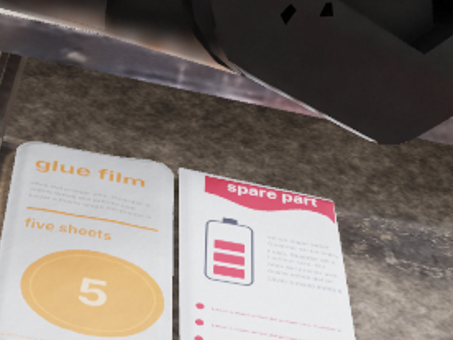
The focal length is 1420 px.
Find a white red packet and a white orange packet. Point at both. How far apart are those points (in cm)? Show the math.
White red packet: at (261, 238), depth ≈ 76.5 cm
White orange packet: at (68, 273), depth ≈ 71.3 cm
Offset across the image ≈ 10.3 cm
Depth offset = 76.5 - 71.3 = 5.2 cm
Straight-line distance = √(offset across the image² + depth offset²) = √(10.3² + 5.2²) = 11.5 cm
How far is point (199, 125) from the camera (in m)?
0.850
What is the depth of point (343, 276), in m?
0.759
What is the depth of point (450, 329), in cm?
75.7
